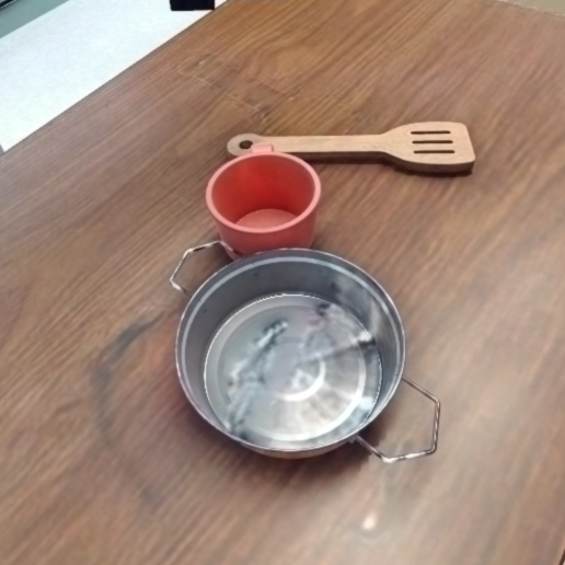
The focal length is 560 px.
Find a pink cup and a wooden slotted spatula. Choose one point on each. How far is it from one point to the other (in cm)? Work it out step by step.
Pink cup: pixel (267, 180), depth ≈ 31.8 cm
Wooden slotted spatula: pixel (428, 138), depth ≈ 35.2 cm
Gap across the image ≈ 10.7 cm
Depth gap = 35.2 - 31.8 = 3.4 cm
Distance = sqrt(gap across the image^2 + depth gap^2) = sqrt(10.7^2 + 3.4^2) = 11.2 cm
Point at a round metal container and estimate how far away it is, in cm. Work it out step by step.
Position in the image: (308, 349)
Edge pixels: (175, 345), (406, 355)
Apparent size = sqrt((406 - 175)^2 + (355 - 345)^2) = 231 px
Actual size ≈ 10.1 cm
Distance = focal length * actual size / apparent size = 560 * 10.1 / 231 = 24.5 cm
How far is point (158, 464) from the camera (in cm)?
24.4
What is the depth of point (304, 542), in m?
0.22
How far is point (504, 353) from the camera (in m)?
0.26
